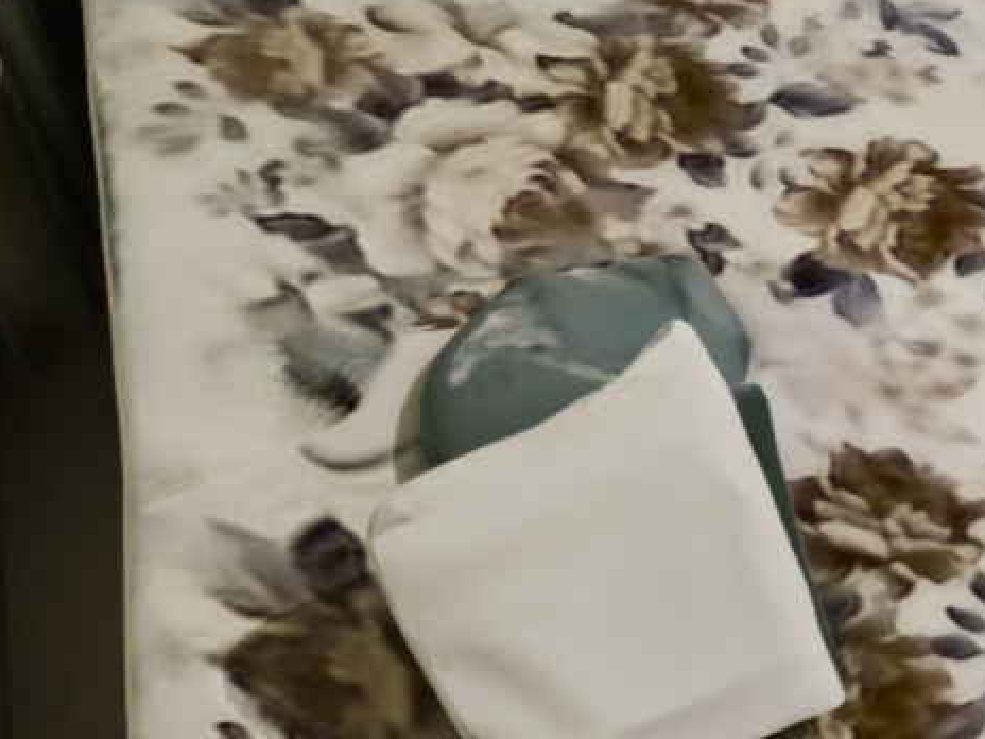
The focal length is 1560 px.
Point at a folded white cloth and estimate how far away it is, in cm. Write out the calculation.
Position in the image: (612, 644)
Edge pixels: (414, 656), (776, 505)
Span in the image = √((776 − 414)² + (656 − 505)²) = 392 px
True span ≈ 25.2 cm
Distance from the camera = focal length × true span ÷ span in the image = 1560 × 25.2 ÷ 392 = 100.3 cm
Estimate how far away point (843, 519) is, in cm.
112.0
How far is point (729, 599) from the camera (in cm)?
99.2
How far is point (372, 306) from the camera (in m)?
1.213
